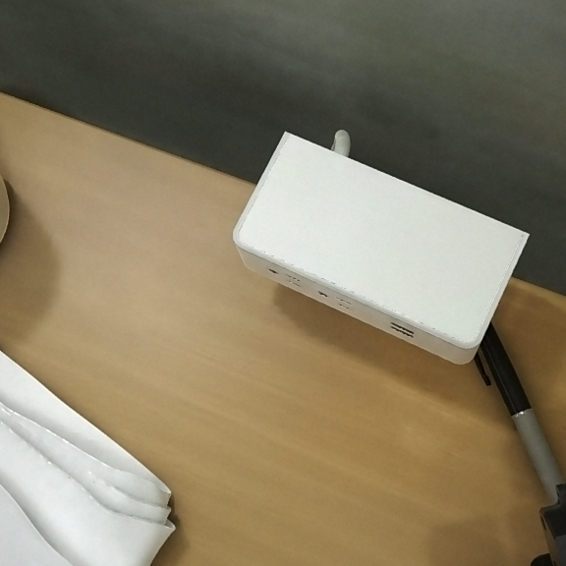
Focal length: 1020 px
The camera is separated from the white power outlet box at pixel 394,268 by 524 mm.
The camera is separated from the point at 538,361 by 586 mm.
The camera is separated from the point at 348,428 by 585 mm.
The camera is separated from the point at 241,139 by 830 mm.
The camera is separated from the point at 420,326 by 515 mm.
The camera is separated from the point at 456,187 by 745 mm.
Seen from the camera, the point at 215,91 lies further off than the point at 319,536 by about 196 mm.
